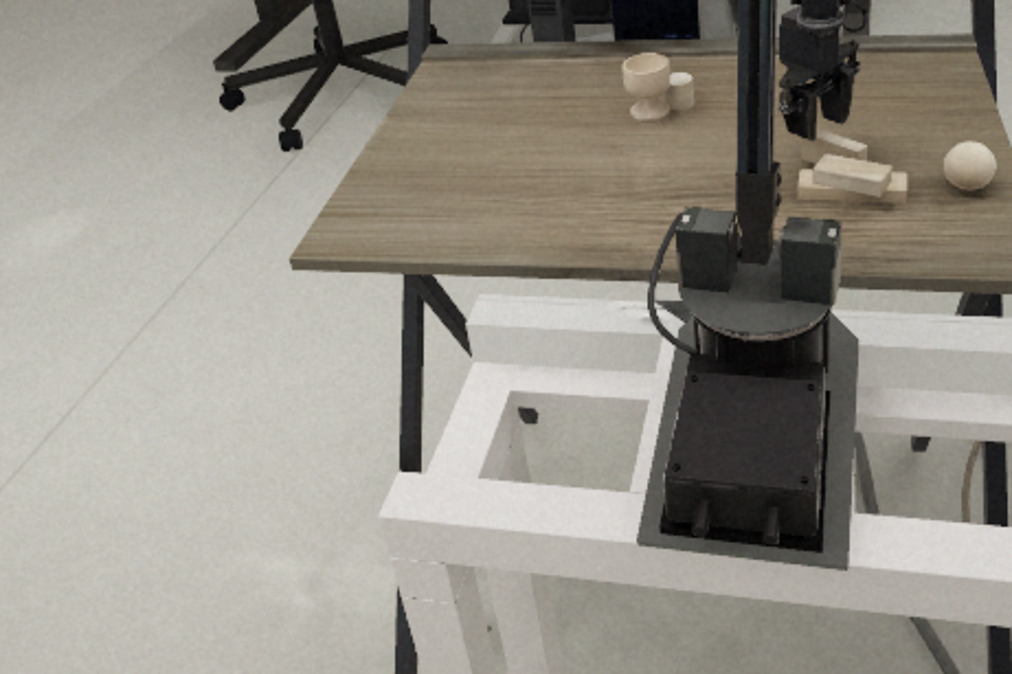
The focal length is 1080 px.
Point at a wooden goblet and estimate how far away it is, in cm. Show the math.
Location: (642, 69)
Edges: (646, 53), (646, 122)
Apparent span = 122 - 53 = 69 px
True span ≈ 7.3 cm
Depth = focal length × true span / apparent span = 1080 × 7.3 / 69 = 114.3 cm
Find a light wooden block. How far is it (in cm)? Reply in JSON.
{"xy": [898, 192], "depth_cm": 92.1}
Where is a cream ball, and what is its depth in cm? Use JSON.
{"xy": [980, 167], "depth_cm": 90.5}
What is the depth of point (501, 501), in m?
0.705
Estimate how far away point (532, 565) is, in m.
0.697
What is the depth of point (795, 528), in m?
0.632
